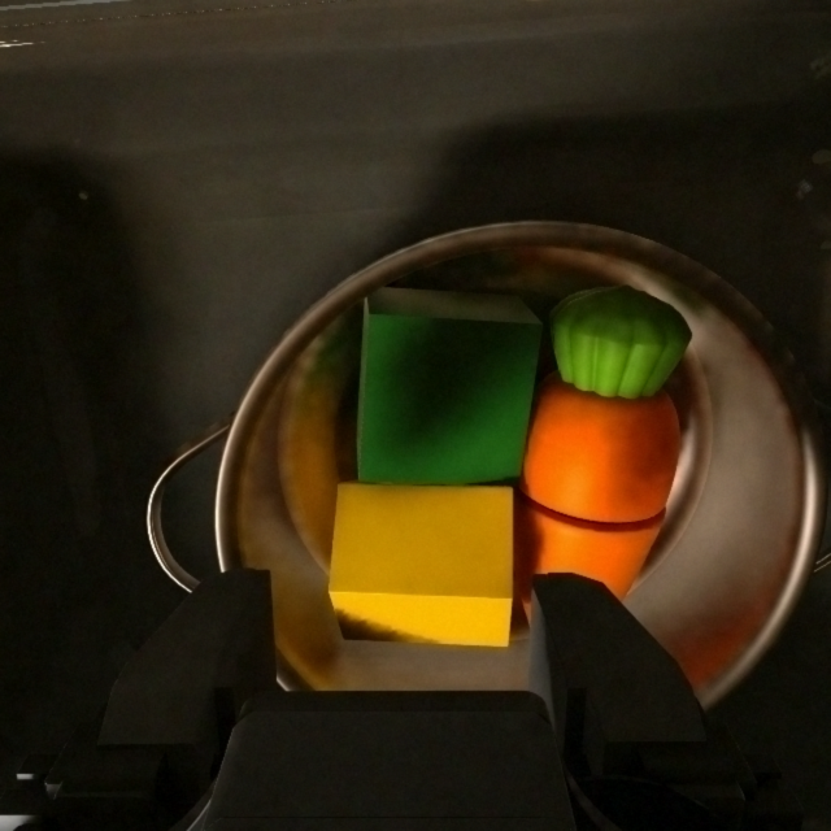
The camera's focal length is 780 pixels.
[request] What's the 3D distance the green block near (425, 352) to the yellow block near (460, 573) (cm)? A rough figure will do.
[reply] 5 cm
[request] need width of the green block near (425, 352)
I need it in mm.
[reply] 37 mm
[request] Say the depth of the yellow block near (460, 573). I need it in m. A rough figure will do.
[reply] 0.17 m
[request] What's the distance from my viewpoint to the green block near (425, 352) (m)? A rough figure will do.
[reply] 0.16 m
